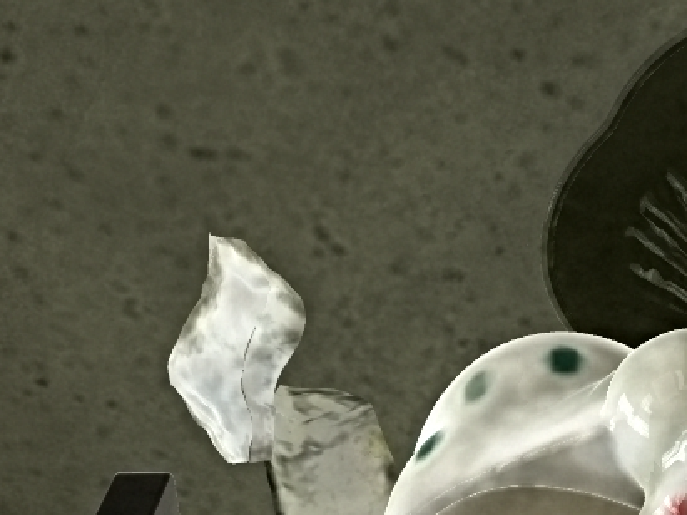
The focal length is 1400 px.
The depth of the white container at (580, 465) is 16.1 cm.
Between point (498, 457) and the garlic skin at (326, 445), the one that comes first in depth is point (498, 457).
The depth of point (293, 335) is 17.7 cm.
